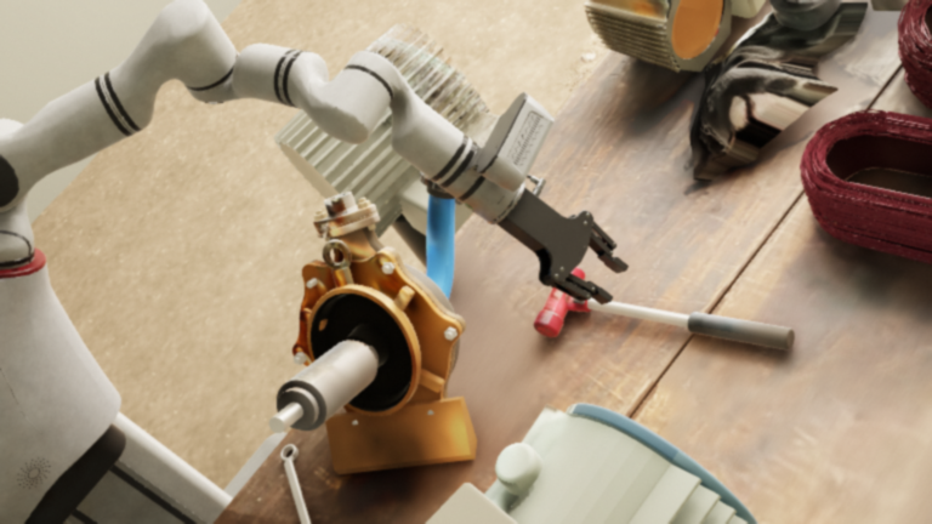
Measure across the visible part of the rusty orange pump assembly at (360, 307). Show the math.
Physical size ≈ 31.6 cm
Opposite edges: (350, 191), (376, 470)
Size in the image = √((376 − 350)² + (470 − 191)²) = 280 px
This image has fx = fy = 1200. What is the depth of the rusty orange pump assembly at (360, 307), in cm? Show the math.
Distance from the camera = focal length × physical size / size in the image = 1200 × 31.6 / 280 = 135.4 cm
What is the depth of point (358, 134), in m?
1.157
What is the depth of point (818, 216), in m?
1.258
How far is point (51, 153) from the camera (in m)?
1.258
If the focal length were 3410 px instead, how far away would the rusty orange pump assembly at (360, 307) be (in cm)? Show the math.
Distance from the camera = focal length × physical size / size in the image = 3410 × 31.6 / 280 = 384.8 cm
